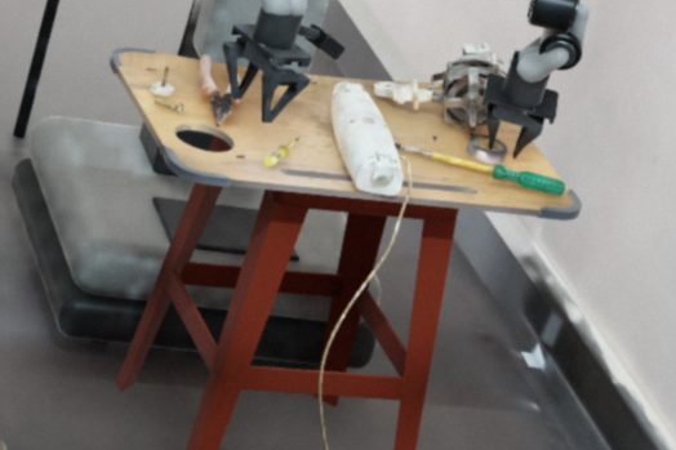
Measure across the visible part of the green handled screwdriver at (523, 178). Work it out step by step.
Actual size ≈ 10.2 cm
Opposite edges: (492, 170), (564, 189)
Apparent size = √((564 - 492)² + (189 - 170)²) = 74 px
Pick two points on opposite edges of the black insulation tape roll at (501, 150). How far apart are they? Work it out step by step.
Actual size ≈ 5.4 cm
Opposite edges: (468, 143), (505, 155)
Apparent size = √((505 - 468)² + (155 - 143)²) = 39 px
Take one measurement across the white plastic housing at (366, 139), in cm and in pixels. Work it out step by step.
Actual size ≈ 7.3 cm
Opposite edges: (339, 149), (389, 131)
Apparent size = √((389 - 339)² + (149 - 131)²) = 53 px
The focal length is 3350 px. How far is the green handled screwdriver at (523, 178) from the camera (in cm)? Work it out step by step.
Depth = focal length × actual size / apparent size = 3350 × 10.2 / 74 = 461.8 cm
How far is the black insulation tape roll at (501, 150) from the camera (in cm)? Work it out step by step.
Depth = focal length × actual size / apparent size = 3350 × 5.4 / 39 = 463.8 cm
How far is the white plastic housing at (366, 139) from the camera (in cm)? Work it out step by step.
Depth = focal length × actual size / apparent size = 3350 × 7.3 / 53 = 461.4 cm
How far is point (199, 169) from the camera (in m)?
4.365
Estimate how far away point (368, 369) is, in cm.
513.0
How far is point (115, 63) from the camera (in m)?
4.607
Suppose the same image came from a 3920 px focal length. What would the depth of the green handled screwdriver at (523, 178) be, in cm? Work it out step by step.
Depth = focal length × actual size / apparent size = 3920 × 10.2 / 74 = 540.3 cm
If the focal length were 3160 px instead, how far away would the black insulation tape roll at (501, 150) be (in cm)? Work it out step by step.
Depth = focal length × actual size / apparent size = 3160 × 5.4 / 39 = 437.5 cm
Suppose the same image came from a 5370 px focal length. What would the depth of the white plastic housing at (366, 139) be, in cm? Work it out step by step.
Depth = focal length × actual size / apparent size = 5370 × 7.3 / 53 = 739.6 cm
